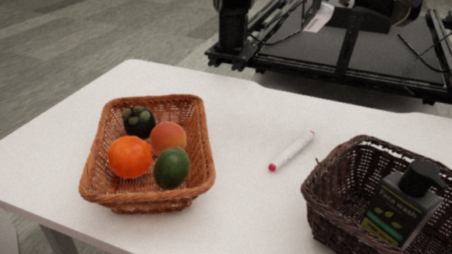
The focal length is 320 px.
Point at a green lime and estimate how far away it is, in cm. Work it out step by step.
Position in the image: (169, 162)
Edge pixels: (156, 183), (186, 153)
Apparent span = √((186 - 156)² + (183 - 153)²) = 42 px
Physical span ≈ 6.7 cm
Distance from the camera = focal length · physical span / apparent span = 320 · 6.7 / 42 = 51.0 cm
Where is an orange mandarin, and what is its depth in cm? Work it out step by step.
Position in the image: (125, 159)
Edge pixels: (107, 157), (151, 157)
Apparent span = 151 - 107 = 44 px
Physical span ≈ 7.1 cm
Distance from the camera = focal length · physical span / apparent span = 320 · 7.1 / 44 = 51.6 cm
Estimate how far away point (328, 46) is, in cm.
101.8
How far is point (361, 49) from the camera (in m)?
1.00
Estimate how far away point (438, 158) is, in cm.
61.8
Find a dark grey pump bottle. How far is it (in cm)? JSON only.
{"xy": [406, 201], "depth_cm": 38.0}
